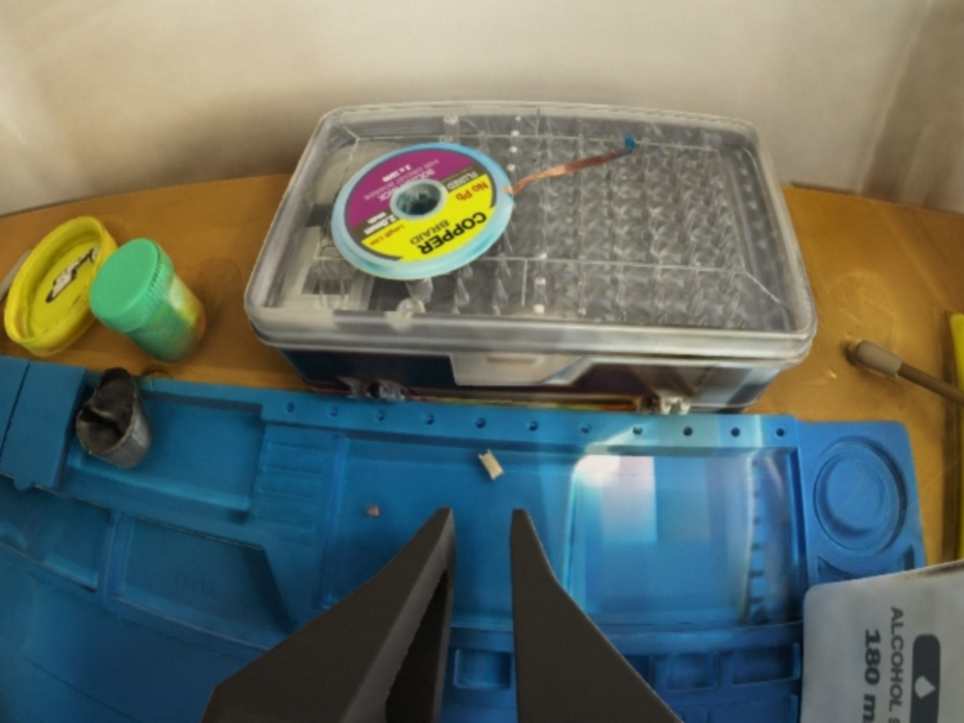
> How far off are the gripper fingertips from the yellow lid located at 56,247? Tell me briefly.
Looks like 27.1 centimetres.
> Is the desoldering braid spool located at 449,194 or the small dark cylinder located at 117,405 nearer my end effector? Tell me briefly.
Should be the desoldering braid spool.
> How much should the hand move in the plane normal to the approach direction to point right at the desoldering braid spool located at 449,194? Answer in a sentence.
It's 1.0 centimetres to the left and 7.1 centimetres up in the gripper's frame.
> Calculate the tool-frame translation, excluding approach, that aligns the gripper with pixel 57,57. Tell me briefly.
Shift 20.9 centimetres to the left and 14.9 centimetres up.
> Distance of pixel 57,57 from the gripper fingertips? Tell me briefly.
I'd put it at 27.6 centimetres.
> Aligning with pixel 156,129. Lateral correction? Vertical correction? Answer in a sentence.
17.2 centimetres to the left and 10.2 centimetres up should do it.
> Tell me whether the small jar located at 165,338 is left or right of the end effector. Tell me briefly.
Looks like left.
